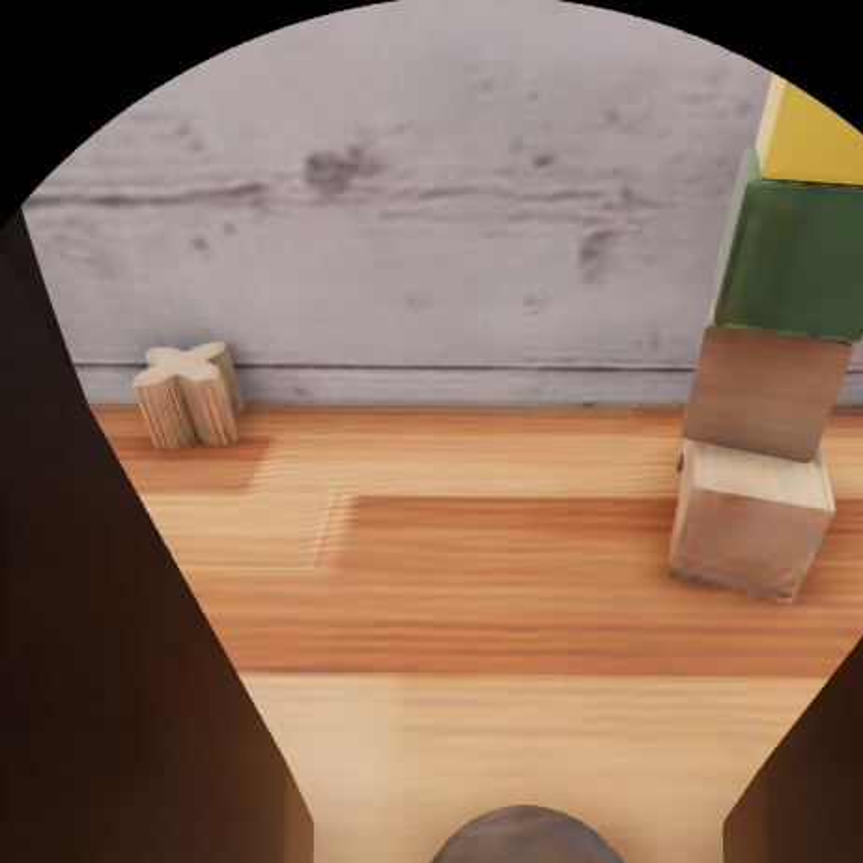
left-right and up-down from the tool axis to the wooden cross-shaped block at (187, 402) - 9.5 centimeters to the left, 8.7 centimeters up
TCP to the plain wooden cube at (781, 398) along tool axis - 4.1 centimeters
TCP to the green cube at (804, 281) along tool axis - 2.3 centimeters
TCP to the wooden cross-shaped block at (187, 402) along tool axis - 9.7 centimeters
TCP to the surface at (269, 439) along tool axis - 10.8 centimeters
